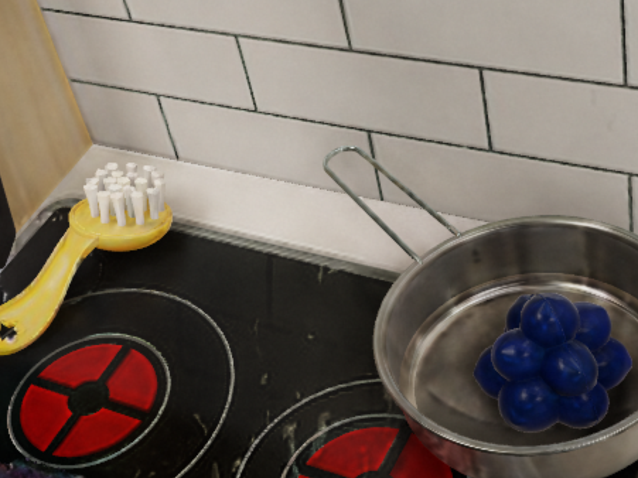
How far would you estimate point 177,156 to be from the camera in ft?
1.79

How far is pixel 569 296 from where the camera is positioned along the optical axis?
443 mm

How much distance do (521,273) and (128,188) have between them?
0.15m

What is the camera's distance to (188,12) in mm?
480

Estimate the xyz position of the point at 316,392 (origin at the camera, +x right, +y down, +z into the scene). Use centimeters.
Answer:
(-0.1, 5.2, 43.4)

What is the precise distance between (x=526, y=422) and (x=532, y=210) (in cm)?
10.1

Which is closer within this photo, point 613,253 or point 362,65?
point 613,253

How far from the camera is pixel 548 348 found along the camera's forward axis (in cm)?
39.5

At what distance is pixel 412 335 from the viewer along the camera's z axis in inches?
17.18

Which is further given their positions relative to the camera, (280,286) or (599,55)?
(280,286)

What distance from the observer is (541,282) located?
0.45m

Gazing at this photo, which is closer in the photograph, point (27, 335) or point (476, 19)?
point (476, 19)

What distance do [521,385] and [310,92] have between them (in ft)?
0.48

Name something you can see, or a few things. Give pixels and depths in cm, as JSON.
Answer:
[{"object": "yellow brush", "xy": [135, 219], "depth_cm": 49.7}]

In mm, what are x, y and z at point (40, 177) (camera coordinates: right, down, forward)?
(-121, -27, 541)

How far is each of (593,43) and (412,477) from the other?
0.487ft

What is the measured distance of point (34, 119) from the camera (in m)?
0.53

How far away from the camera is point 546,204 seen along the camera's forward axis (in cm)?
46.4
